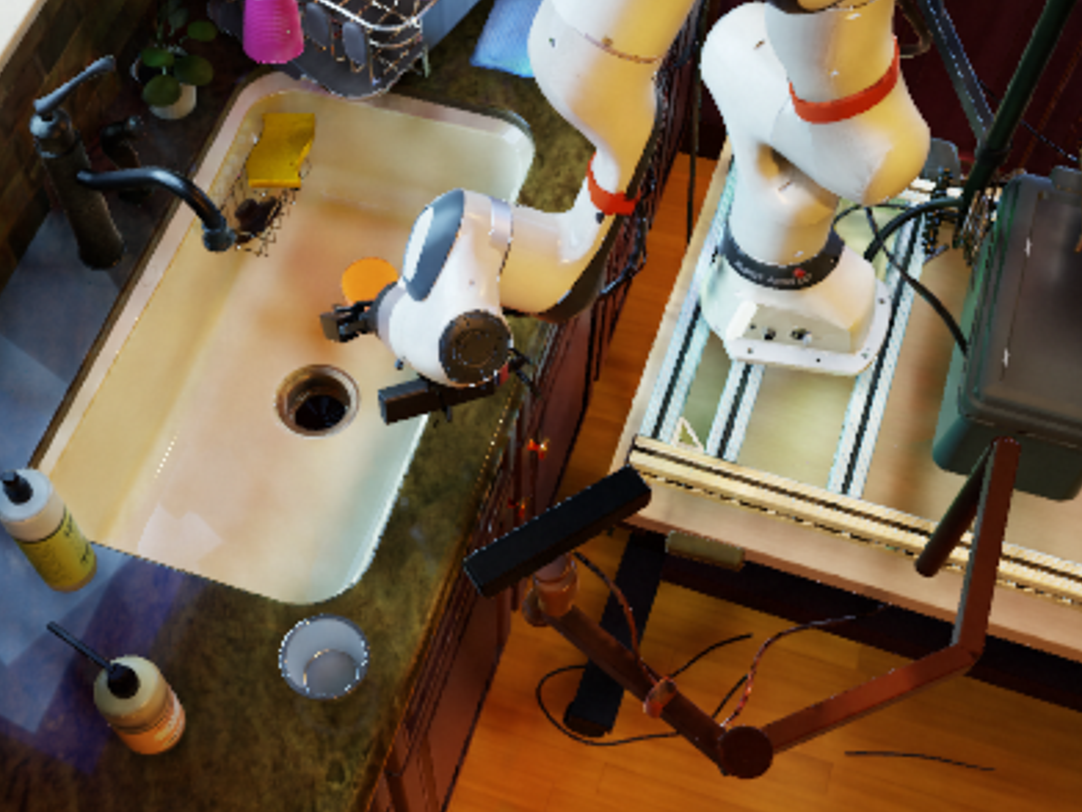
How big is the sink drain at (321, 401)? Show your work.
True size ≈ 11.0 cm
Edge pixels: (276, 401), (358, 401)
Apparent size = 358 − 276 = 82 px
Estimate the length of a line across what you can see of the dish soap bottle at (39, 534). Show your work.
True size ≈ 6.1 cm
Edge pixels: (19, 548), (71, 513)
Apparent size = √((71 − 19)² + (548 − 513)²) = 63 px
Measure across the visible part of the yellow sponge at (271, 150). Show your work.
True size ≈ 7.6 cm
Edge pixels: (251, 150), (308, 150)
Apparent size = 308 − 251 = 57 px
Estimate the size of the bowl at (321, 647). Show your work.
True size ≈ 8.8 cm
Edge pixels: (306, 695), (344, 618)
Apparent size = √((344 − 306)² + (695 − 618)²) = 86 px
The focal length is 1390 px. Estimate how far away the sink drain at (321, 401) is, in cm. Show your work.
Distance = focal length × true size / apparent size = 1390 × 11.0 / 82 = 186.5 cm
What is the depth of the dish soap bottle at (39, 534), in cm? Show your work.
Distance = focal length × true size / apparent size = 1390 × 6.1 / 63 = 134.6 cm
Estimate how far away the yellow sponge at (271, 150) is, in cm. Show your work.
Distance = focal length × true size / apparent size = 1390 × 7.6 / 57 = 185.3 cm
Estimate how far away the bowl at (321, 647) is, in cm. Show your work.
Distance = focal length × true size / apparent size = 1390 × 8.8 / 86 = 142.2 cm
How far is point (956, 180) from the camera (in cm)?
175.2
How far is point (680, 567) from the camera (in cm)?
225.7
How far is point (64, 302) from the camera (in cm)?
167.5
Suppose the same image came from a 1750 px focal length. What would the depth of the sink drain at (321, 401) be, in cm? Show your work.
Distance = focal length × true size / apparent size = 1750 × 11.0 / 82 = 234.8 cm
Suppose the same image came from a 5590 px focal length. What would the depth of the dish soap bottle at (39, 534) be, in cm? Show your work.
Distance = focal length × true size / apparent size = 5590 × 6.1 / 63 = 541.3 cm
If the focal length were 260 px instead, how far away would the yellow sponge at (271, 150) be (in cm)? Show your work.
Distance = focal length × true size / apparent size = 260 × 7.6 / 57 = 34.7 cm
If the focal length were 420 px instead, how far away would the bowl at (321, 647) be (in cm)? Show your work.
Distance = focal length × true size / apparent size = 420 × 8.8 / 86 = 43.0 cm
